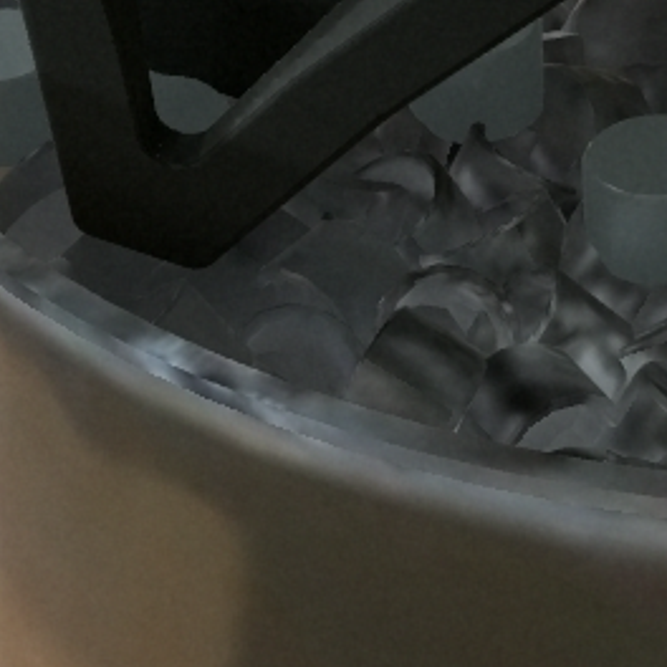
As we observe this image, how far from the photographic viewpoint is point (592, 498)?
0.31 metres

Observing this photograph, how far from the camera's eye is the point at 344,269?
0.39 meters

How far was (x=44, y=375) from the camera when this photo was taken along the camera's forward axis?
0.34 meters

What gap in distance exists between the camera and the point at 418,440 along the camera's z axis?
313 millimetres

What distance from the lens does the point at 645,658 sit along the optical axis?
0.32 metres

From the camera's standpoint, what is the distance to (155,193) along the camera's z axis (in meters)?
0.39

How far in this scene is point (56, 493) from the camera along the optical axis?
1.148ft

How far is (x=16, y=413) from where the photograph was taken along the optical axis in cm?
34.9

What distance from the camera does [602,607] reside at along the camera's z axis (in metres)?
0.32
